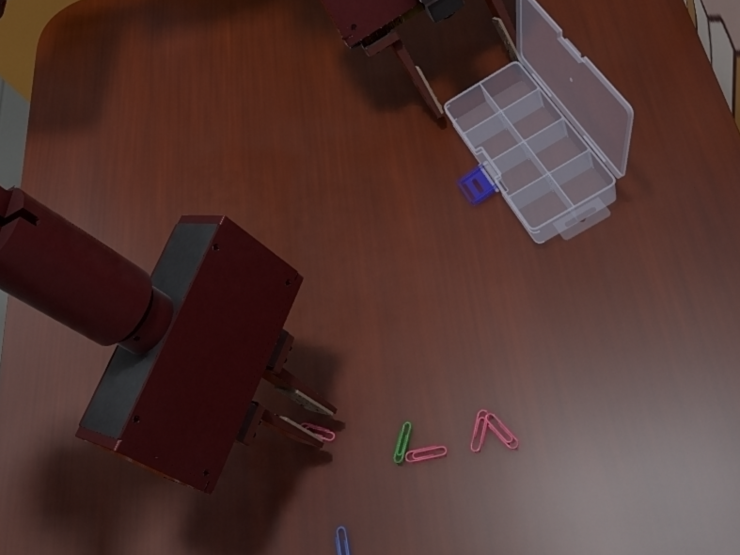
Q1. From the camera, how far is the clear plastic sorting box at (555, 162)? [centimeters]
A1. 62.6cm

Q2. What's the depth to the surface at (661, 55)? [centimeters]
A2. 64.0cm

Q3. Answer this for the image: the surface at (319, 306) closer to the camera than the surface at (19, 216)? True or false?
A3. false

Q4. Camera distance of the surface at (212, 334)? [centimeters]
A4. 47.8cm

Q5. Could you tell me how far apart the surface at (448, 541) and the clear plastic sorting box at (555, 162) really are? [centimeters]
A5. 27.3cm

Q6. Distance of the surface at (319, 306) relative to the surface at (19, 216)? [centimeters]
A6. 27.9cm

Q7. Let me know the depth of the surface at (232, 432). [centimeters]
A7. 49.2cm

